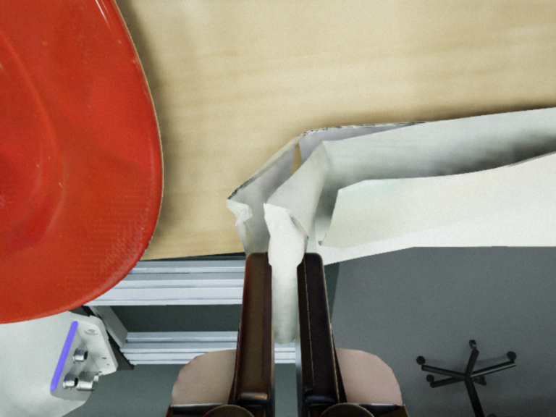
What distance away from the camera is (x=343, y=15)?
0.364 feet

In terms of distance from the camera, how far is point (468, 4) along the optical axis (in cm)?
10.9

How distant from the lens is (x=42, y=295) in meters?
0.182

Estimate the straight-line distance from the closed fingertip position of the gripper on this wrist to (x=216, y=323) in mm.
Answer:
461

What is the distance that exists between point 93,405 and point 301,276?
2.926 ft

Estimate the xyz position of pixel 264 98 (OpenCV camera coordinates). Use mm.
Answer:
(-5, -37, 130)

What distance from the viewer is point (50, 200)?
0.151 meters

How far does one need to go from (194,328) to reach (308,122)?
0.471 m

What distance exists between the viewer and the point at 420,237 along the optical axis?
176mm

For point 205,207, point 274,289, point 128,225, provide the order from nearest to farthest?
point 274,289
point 128,225
point 205,207

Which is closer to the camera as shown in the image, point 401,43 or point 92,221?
point 401,43

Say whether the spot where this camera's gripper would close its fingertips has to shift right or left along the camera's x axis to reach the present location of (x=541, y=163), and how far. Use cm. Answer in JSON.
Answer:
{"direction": "right", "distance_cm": 7.7}

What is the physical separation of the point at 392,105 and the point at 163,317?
1.550 feet

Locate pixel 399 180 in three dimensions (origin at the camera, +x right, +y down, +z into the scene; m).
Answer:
(0.032, -0.007, 0.100)

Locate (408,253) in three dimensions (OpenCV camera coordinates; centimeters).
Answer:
(61.3, 20.9, 180.4)

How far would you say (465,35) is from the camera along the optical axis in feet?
0.377

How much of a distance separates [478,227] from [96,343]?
0.488 metres

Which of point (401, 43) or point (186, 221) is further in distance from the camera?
point (186, 221)

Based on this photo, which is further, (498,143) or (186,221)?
(186,221)

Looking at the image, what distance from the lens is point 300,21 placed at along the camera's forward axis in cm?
11.2

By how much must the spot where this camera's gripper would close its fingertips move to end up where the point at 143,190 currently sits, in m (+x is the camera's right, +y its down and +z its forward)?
(-0.047, -0.024, 0.025)

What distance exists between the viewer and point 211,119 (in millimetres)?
136

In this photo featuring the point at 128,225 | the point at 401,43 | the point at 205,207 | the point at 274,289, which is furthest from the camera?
the point at 205,207

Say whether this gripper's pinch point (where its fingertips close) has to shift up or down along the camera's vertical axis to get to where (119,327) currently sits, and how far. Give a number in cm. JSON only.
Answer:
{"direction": "down", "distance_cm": 14.5}

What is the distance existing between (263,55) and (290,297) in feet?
0.245

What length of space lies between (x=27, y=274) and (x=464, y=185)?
7.20 inches

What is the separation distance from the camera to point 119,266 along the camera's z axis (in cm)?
16.0
